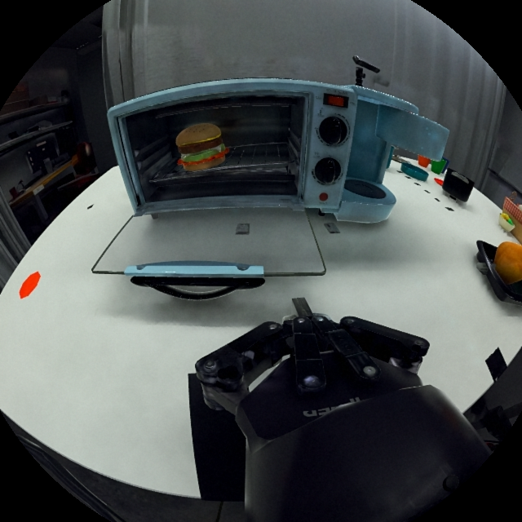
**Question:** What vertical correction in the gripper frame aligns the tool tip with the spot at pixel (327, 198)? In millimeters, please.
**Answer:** up by 104 millimeters

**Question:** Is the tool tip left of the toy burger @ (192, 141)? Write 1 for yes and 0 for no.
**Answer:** 0

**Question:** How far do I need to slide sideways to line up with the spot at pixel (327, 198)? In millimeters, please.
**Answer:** right by 63 millimeters

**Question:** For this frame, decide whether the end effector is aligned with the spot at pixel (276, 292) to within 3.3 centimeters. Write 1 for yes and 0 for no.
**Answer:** 1

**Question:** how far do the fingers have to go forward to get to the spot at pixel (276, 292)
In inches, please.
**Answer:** 1.8 inches

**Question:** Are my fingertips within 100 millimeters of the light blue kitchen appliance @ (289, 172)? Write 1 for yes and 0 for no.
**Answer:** 0

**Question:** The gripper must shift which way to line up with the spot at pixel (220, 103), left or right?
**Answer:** left

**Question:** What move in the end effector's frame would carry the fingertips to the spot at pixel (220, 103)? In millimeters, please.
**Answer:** left by 92 millimeters / up by 258 millimeters / forward by 136 millimeters

